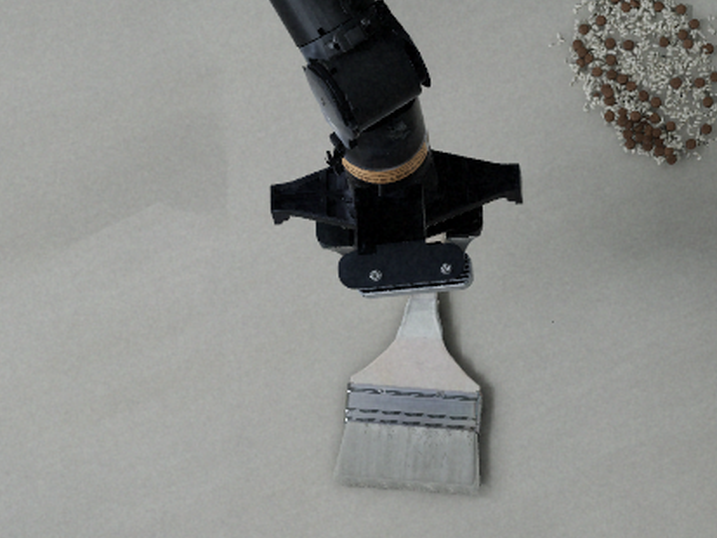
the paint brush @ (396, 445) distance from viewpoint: 2.8 meters
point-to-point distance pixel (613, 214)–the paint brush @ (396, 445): 0.2 meters
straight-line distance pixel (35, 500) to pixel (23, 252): 0.2 meters
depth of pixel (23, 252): 2.8 meters
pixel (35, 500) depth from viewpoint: 2.8 meters
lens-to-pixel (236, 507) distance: 2.8 meters
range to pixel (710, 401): 2.8 meters
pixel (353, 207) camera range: 2.6 meters
